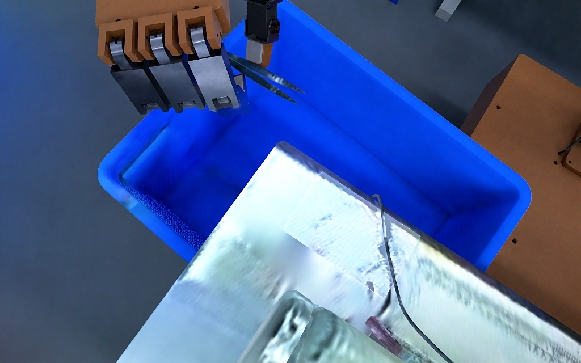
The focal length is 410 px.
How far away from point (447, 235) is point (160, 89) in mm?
564

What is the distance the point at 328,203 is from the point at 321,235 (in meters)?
0.04

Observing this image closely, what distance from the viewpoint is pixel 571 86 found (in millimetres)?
999

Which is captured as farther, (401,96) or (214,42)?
(401,96)

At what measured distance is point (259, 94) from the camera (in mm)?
847

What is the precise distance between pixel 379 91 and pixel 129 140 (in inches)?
15.36

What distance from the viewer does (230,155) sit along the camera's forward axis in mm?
816

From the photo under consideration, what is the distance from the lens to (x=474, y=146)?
0.62 meters

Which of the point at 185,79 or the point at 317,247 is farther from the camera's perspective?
the point at 317,247

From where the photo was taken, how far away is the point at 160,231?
1.855 ft

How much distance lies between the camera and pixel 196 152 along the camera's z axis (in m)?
0.79

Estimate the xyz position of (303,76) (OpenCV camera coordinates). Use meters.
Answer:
(0.024, -0.200, 0.777)

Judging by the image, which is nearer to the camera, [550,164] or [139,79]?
[139,79]

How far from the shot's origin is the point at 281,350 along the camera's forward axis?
0.765ft

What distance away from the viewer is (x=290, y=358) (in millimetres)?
240

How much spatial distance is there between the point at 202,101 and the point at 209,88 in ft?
0.10

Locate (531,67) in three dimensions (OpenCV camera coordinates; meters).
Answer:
(0.592, -0.280, 1.006)
